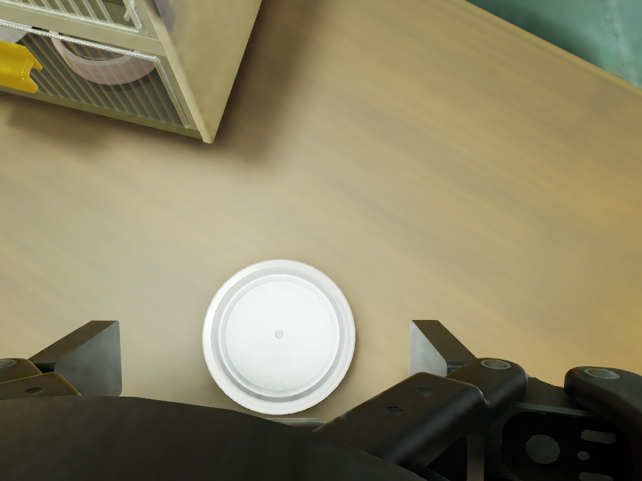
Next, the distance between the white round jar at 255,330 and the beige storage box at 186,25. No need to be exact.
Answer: Going straight from the white round jar at 255,330 to the beige storage box at 186,25 covers 5 inches.
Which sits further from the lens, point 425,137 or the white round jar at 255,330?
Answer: From the camera's viewpoint, the farther of the white round jar at 255,330 and point 425,137 is point 425,137.
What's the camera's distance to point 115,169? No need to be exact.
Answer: Point 115,169 lies at roughly 11 inches from the camera.
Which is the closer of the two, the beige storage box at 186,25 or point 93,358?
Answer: Between the beige storage box at 186,25 and point 93,358, the one that comes first in depth is point 93,358.
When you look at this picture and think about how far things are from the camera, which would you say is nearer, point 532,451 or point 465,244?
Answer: Weighing point 532,451 against point 465,244 for camera distance, the nearer is point 532,451.
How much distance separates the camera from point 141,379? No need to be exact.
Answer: As far as I can tell, point 141,379 is 10 inches from the camera.
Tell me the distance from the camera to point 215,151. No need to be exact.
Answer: The camera is separated from point 215,151 by 11 inches.
